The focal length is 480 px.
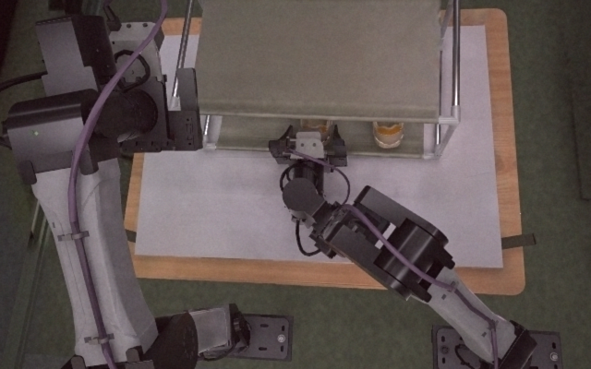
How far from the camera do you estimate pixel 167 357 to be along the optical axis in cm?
45.3

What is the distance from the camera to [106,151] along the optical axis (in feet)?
1.396

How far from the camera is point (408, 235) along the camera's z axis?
1.878 ft

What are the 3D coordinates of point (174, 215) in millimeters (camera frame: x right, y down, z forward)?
(-249, 63, 974)

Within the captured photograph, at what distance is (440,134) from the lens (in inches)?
37.32

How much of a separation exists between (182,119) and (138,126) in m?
0.074

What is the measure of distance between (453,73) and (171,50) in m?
0.633

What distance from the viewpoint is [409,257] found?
0.564 metres

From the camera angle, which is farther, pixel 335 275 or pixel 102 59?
pixel 335 275

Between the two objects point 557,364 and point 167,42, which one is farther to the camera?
point 167,42

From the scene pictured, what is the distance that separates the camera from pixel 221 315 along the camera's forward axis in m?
0.715

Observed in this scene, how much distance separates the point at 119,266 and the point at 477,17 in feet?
3.030

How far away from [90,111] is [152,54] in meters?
0.169

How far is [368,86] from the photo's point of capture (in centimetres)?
79.0

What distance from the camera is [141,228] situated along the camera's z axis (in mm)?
975

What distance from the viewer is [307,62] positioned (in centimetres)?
81.7

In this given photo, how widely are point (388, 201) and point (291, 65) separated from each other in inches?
13.40

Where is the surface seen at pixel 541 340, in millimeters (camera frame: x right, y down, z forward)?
(415, 264, 802)

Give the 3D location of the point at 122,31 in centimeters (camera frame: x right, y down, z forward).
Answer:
(-20.1, -17.7, 55.2)

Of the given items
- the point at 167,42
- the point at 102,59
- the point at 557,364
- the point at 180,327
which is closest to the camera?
the point at 102,59

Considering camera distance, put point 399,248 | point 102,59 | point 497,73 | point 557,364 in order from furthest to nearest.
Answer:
point 497,73
point 557,364
point 399,248
point 102,59

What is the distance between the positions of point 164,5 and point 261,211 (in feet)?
1.865

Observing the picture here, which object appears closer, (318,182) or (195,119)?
(195,119)
